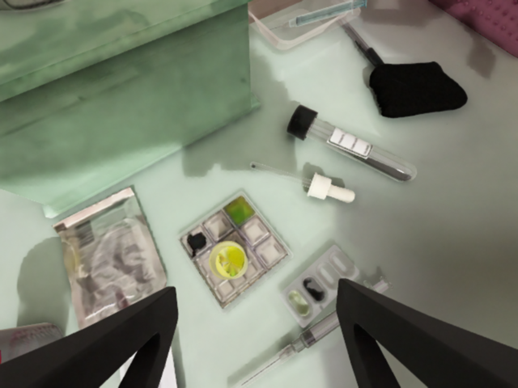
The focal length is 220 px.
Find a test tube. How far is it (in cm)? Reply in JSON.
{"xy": [320, 131], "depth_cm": 21.8}
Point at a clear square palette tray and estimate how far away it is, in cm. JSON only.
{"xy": [237, 212], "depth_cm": 20.8}
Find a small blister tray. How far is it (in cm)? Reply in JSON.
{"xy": [317, 284], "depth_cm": 18.4}
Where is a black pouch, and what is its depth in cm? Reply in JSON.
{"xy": [406, 94], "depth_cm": 24.3}
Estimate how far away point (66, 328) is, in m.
0.176
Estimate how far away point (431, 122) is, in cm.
25.0
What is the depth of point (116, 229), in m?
0.200
